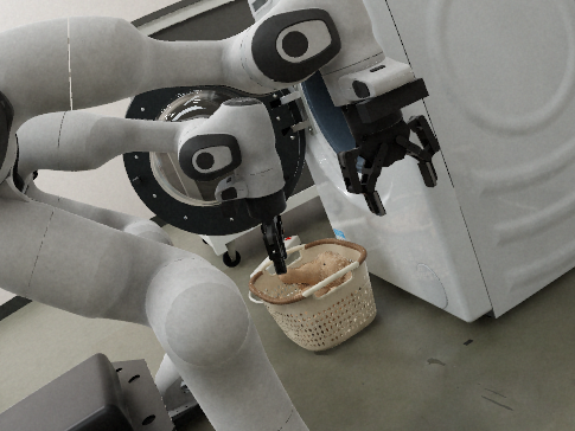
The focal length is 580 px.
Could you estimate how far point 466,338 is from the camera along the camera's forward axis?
1025 millimetres

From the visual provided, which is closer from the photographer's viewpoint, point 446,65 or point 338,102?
point 338,102

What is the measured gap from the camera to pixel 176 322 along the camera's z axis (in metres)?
0.591

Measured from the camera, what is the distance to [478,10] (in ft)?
3.045

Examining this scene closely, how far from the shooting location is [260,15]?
1.356 metres

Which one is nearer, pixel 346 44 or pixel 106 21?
pixel 106 21

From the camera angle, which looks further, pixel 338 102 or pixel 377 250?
pixel 377 250

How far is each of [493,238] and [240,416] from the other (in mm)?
565

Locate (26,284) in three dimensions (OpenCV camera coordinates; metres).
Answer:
(-0.290, 0.068, 0.600)

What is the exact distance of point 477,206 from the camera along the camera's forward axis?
3.201ft

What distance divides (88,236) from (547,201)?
2.661ft

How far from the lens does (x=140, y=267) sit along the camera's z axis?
2.286 ft

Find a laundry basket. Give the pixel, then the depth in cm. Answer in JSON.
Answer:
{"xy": [356, 325], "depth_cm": 125.4}

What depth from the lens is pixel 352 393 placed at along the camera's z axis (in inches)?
40.11

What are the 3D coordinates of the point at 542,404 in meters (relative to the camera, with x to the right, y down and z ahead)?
(0.373, 0.275, 0.765)

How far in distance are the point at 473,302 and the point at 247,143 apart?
1.619 feet

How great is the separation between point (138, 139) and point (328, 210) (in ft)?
1.887

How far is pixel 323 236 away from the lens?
6.474ft
